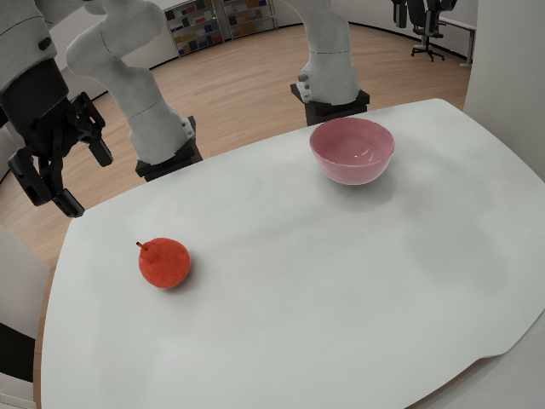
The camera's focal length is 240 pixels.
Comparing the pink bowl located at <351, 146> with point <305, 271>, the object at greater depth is the pink bowl located at <351, 146>.
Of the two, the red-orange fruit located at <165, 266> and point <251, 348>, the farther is the red-orange fruit located at <165, 266>.
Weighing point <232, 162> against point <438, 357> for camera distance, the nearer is point <438, 357>.
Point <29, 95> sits 0.118 m from the camera.
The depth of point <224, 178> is 0.492 m.
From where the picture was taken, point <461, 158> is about 0.400 m away.
